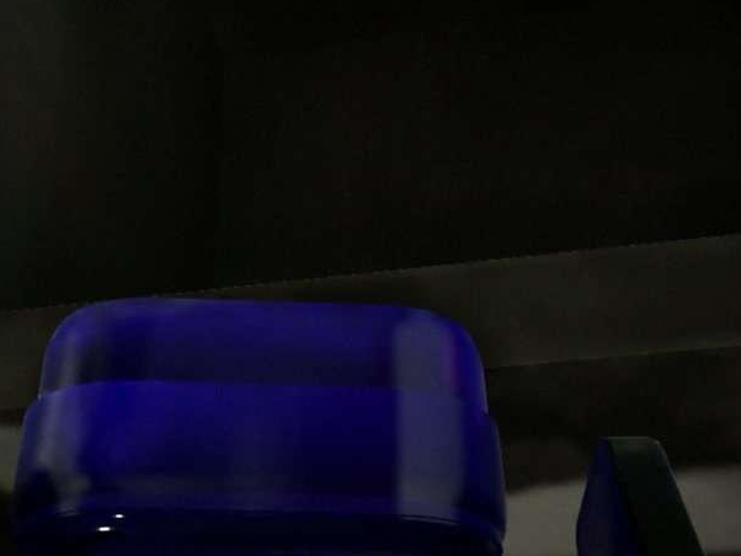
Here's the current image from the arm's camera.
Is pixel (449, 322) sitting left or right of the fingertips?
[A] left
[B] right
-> B
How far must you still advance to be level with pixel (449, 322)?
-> 0.7 centimeters.
